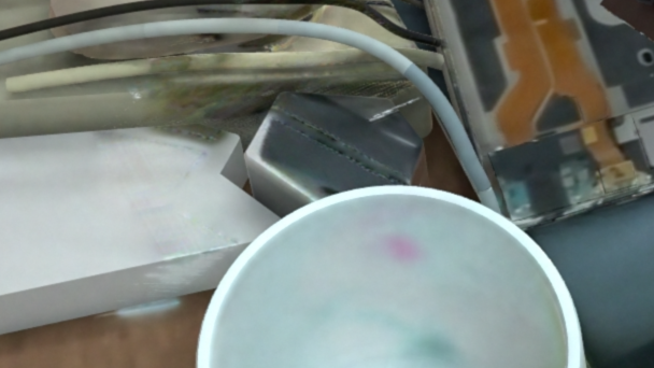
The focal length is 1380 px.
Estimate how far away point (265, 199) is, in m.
0.41
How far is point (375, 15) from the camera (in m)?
0.42
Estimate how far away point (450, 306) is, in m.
0.37
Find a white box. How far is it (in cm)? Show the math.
Position in the image: (142, 239)
Edges: (66, 133), (105, 311)
Span in the image = √((105 - 66)² + (311 - 133)²) = 182 px
Physical span ≈ 5.9 cm
Distance from the camera = focal length × physical span / span in the image = 1380 × 5.9 / 182 = 44.7 cm
